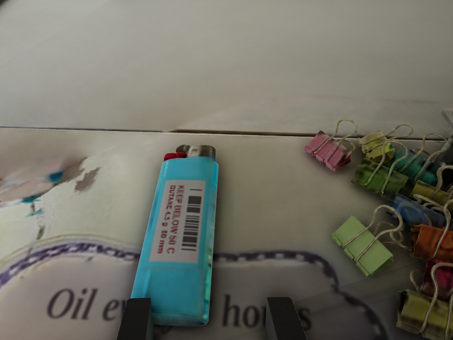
* **the blue lighter z-depth:** 12 cm
* **the rose binder clip at pixel (338, 155) camera distance:** 16 cm
* **depth of the olive yellow binder clip at pixel (415, 316):** 11 cm
* **the green binder clip at pixel (380, 180) camera depth:** 15 cm
